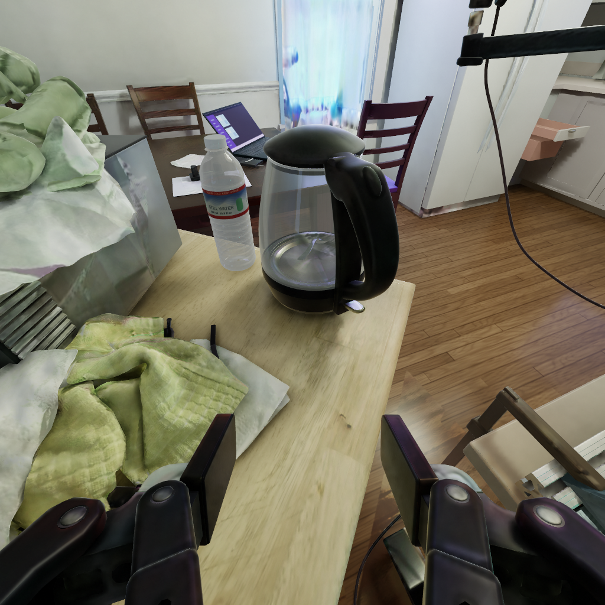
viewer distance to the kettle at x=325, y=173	0.297 m
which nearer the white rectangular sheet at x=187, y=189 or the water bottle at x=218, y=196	The water bottle
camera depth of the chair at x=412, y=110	1.566 m
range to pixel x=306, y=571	0.223 m
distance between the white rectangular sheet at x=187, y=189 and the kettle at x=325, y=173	1.024 m
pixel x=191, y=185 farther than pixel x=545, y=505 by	1.107 m
